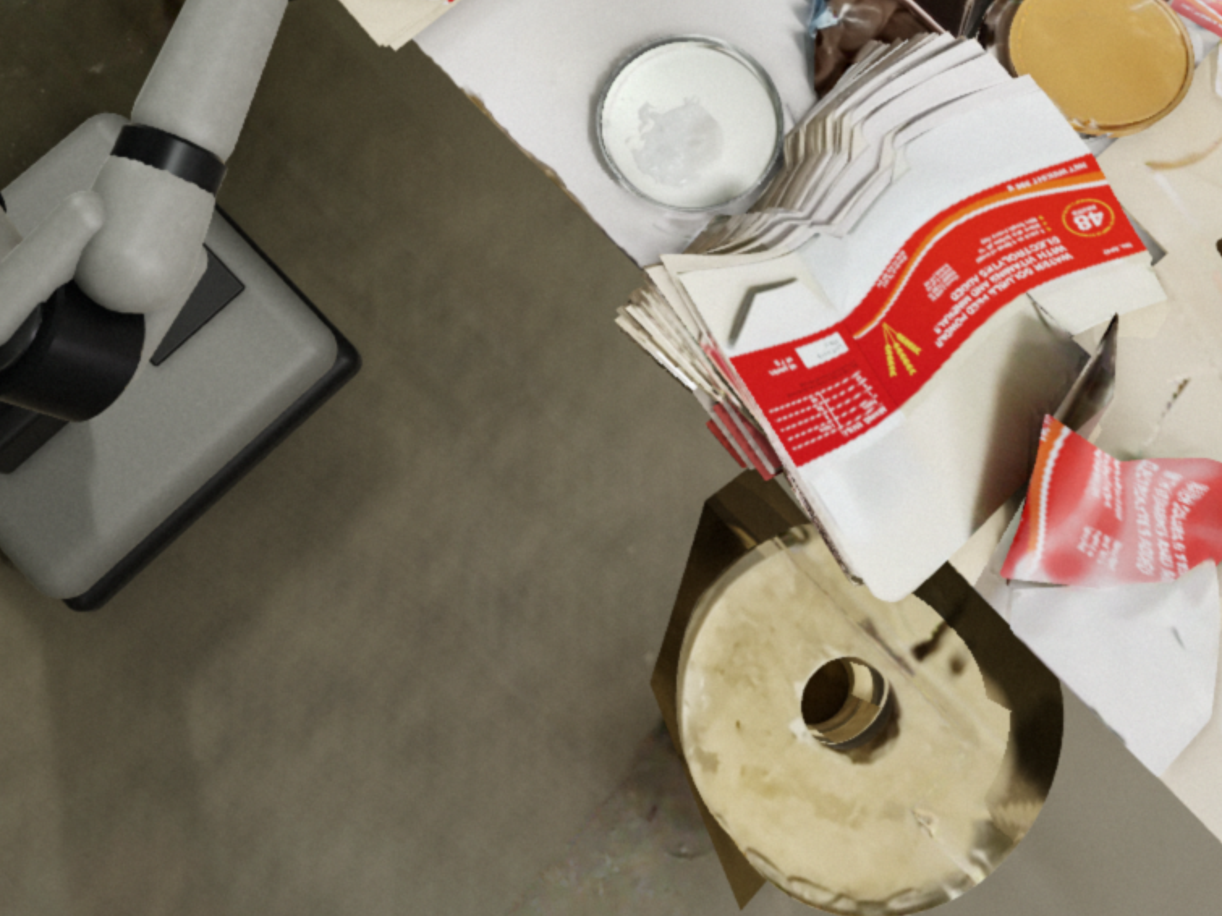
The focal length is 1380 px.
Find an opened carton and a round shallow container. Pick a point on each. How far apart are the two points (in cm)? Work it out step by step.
Opened carton: at (1112, 659), depth ≈ 99.4 cm
Round shallow container: at (691, 151), depth ≈ 108.6 cm
Difference across the image ≈ 48.2 cm
Depth difference = 108.6 - 99.4 = 9.2 cm
Straight-line distance = sqrt(difference across the image^2 + depth difference^2) = sqrt(48.2^2 + 9.2^2) = 49.1 cm
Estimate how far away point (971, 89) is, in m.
1.043
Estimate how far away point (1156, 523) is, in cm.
99.7
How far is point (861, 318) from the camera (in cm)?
101.5
